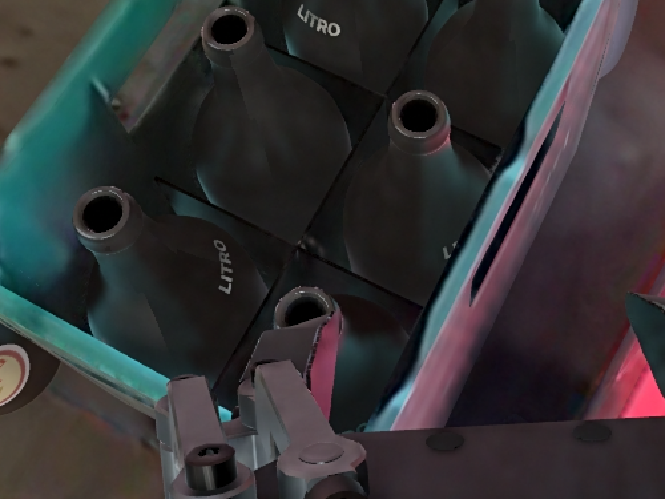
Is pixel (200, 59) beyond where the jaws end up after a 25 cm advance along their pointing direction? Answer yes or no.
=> Yes.
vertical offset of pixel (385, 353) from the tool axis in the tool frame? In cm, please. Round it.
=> Down by 10 cm.
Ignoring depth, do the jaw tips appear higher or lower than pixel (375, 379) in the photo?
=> Higher.
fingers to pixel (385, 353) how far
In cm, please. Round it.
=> Approx. 26 cm.
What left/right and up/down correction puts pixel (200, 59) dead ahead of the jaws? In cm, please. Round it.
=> Left by 13 cm and up by 4 cm.
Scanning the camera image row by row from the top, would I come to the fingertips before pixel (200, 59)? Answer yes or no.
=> No.
